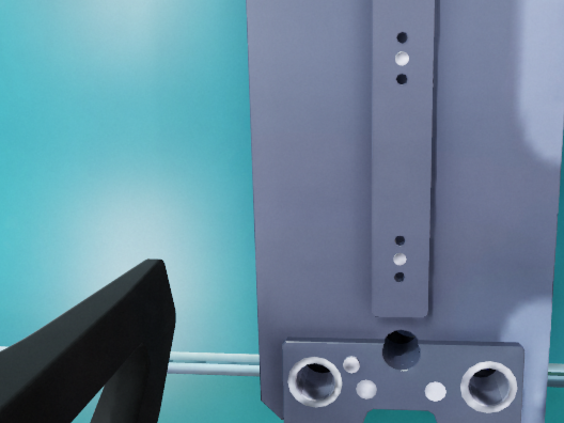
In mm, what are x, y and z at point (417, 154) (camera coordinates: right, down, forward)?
(23, -10, 118)

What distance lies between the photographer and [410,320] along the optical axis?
126mm

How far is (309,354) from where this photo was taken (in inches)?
5.05

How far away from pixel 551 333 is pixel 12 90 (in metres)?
0.149

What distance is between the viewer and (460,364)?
0.124 m

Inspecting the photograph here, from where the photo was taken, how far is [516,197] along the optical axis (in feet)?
0.390

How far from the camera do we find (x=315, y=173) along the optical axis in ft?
0.406

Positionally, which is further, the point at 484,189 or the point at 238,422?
the point at 238,422

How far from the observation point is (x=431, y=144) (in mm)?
117

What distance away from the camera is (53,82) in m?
0.181

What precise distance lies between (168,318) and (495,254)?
2.28 inches

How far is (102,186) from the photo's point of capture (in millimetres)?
184

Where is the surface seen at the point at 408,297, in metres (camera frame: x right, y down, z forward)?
(0.022, 0.015, 0.123)

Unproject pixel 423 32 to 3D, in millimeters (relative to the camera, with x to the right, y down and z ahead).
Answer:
(23, -29, 114)

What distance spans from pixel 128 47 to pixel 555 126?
0.346 feet

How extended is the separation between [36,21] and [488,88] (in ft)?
0.379

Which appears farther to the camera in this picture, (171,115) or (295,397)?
(171,115)

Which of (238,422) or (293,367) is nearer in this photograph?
(293,367)

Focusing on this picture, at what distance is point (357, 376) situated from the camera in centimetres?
12.8

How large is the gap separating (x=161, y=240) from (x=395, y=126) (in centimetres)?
8.6
